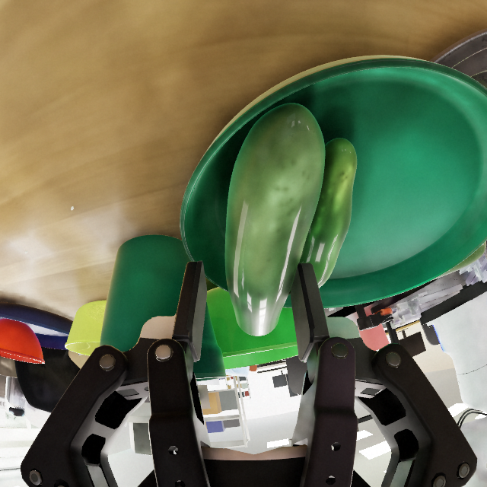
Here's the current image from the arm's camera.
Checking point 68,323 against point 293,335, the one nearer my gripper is point 293,335.
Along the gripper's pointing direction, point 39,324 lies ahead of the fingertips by 0.020 metres.
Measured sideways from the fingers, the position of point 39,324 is 0.229 metres to the left.
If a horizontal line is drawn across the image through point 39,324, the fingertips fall above it.
